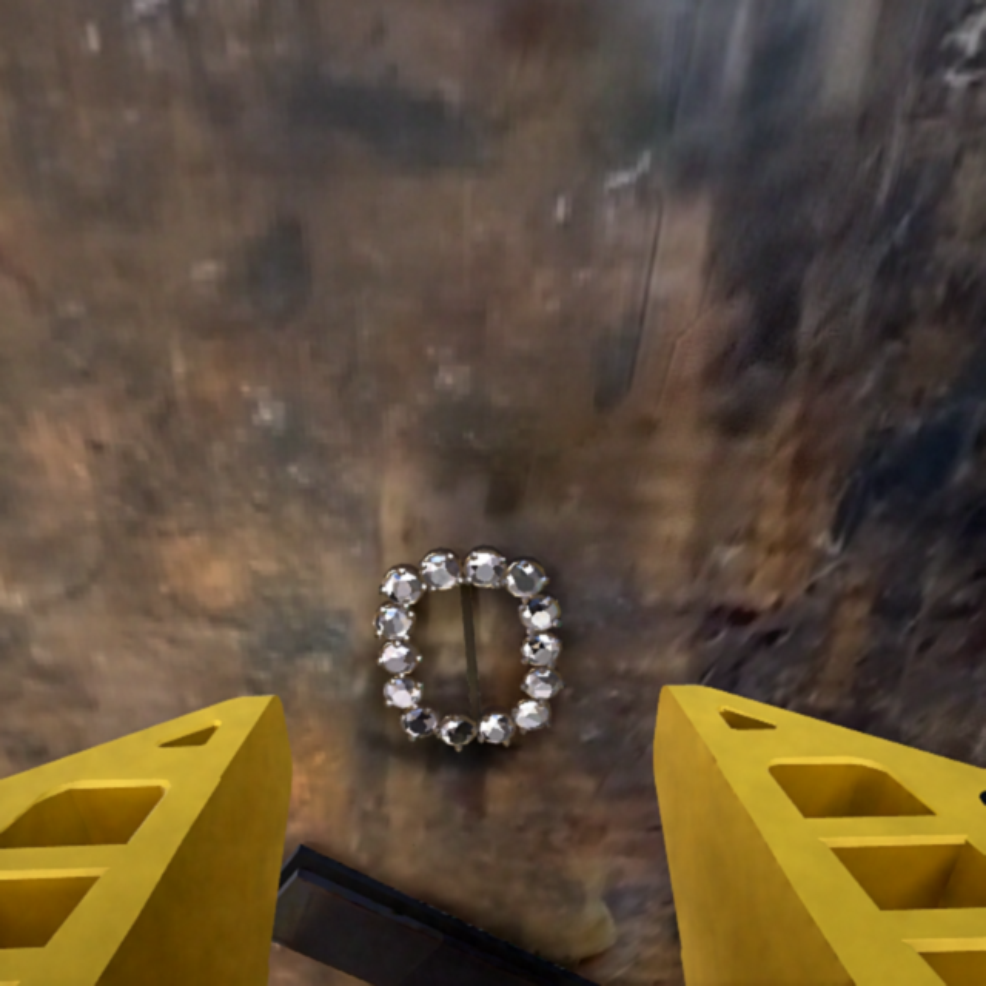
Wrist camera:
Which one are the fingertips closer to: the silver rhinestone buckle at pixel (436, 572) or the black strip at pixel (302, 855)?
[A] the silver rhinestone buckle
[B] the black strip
[A]
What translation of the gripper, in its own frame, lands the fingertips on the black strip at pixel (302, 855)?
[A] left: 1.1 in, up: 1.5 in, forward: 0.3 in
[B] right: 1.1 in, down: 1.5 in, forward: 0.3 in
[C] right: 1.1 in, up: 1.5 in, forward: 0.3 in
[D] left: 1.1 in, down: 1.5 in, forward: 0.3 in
[D]
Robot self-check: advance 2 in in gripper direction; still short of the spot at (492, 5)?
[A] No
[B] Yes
[A]
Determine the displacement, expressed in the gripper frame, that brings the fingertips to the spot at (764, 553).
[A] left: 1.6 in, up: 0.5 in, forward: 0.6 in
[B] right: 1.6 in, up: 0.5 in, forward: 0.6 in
[B]
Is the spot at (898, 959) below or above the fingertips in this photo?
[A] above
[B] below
[B]
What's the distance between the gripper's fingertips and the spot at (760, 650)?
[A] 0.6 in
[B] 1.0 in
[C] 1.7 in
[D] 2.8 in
[C]
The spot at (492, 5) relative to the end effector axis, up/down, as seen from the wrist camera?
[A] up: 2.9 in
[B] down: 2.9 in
[A]
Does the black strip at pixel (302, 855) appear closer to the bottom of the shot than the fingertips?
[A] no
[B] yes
[B]
